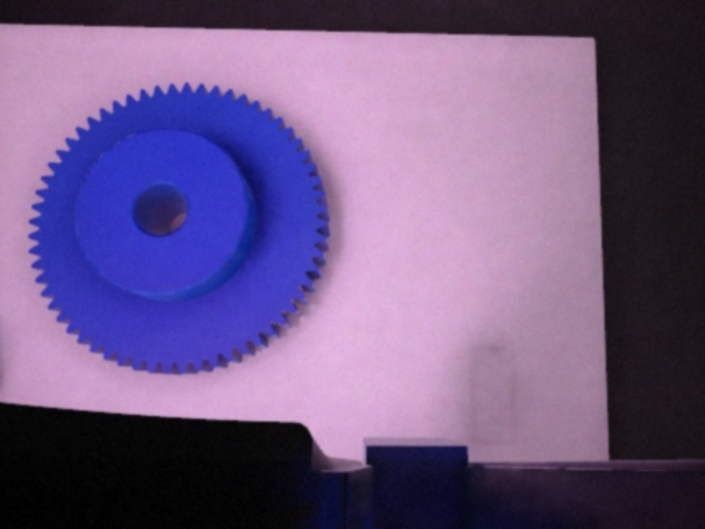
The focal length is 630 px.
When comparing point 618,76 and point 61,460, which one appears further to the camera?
point 618,76

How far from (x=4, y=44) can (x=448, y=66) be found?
0.347ft

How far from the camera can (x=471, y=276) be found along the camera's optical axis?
13.6 centimetres

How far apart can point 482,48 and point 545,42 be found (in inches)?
0.59

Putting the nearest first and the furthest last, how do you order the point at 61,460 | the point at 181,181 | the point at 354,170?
the point at 61,460 < the point at 181,181 < the point at 354,170

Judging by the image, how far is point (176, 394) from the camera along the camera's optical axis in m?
0.133

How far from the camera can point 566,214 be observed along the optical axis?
0.138 metres

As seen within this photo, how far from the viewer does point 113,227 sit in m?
0.119

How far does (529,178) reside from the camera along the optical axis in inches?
5.52

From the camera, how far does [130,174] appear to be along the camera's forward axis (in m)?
0.121

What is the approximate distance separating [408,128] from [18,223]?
0.091 m

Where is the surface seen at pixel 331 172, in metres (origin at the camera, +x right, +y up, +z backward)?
(-0.005, 0.021, -0.142)

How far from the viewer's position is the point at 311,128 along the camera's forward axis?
14.4 cm

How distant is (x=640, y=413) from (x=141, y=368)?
0.107 meters

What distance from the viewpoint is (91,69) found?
5.81 inches

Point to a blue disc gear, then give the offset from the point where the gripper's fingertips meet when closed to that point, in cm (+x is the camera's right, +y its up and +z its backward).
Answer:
(245,161), offset (-2.9, 5.2, -4.8)

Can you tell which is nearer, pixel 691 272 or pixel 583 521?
pixel 583 521

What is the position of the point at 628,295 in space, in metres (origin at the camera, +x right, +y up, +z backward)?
(0.063, -0.007, -0.142)
